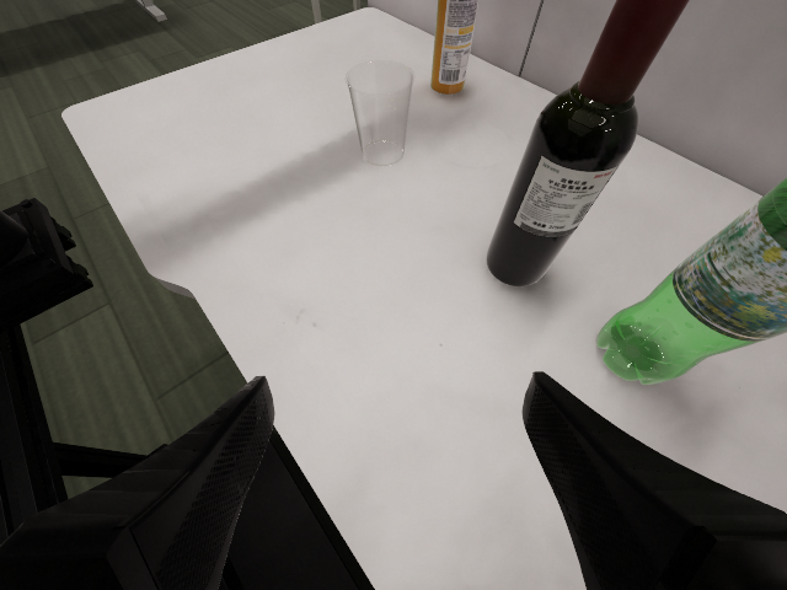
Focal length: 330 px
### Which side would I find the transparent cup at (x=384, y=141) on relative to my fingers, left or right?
In the photo, the transparent cup at (x=384, y=141) is found to the left of the gripper.

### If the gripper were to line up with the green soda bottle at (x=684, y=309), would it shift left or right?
With respect to the fingers, the green soda bottle at (x=684, y=309) is located on the right.

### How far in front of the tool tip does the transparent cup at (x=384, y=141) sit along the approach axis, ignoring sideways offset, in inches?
Depth-wise, along the approach, the transparent cup at (x=384, y=141) lies in front of the fingers by 12.5 inches.

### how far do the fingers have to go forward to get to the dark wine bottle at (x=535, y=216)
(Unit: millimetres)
The fingertips would draw even with the dark wine bottle at (x=535, y=216) after a forward move of 144 millimetres.

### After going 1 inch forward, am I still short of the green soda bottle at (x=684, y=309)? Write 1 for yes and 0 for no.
1

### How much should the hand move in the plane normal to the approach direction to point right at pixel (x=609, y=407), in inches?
The alignment correction needed for pixel (x=609, y=407) in the gripper frame is 6.8 inches to the right and 4.0 inches down.

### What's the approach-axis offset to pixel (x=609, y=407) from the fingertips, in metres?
Along the gripper's pointing direction, pixel (x=609, y=407) lies ahead of the fingertips by 0.102 metres.

